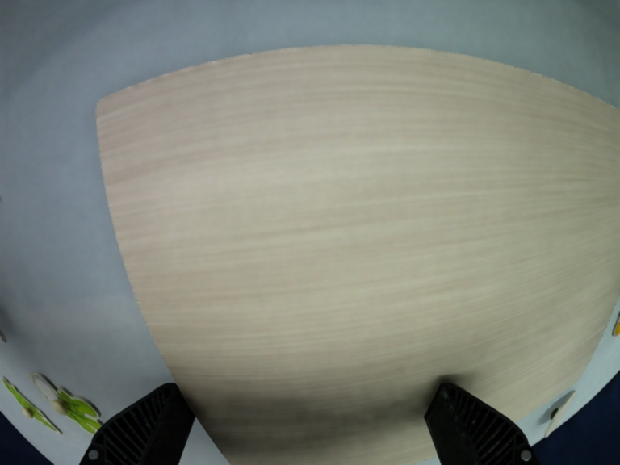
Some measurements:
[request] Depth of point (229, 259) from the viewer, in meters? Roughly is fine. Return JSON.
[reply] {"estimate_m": 0.07}
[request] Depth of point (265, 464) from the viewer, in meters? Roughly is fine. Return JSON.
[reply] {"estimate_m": 0.11}
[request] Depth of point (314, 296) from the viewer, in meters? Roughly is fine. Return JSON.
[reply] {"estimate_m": 0.08}
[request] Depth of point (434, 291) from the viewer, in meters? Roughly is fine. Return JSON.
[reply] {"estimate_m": 0.08}
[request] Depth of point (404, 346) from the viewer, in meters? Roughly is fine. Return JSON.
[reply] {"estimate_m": 0.09}
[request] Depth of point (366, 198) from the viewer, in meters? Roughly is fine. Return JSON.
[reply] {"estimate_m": 0.07}
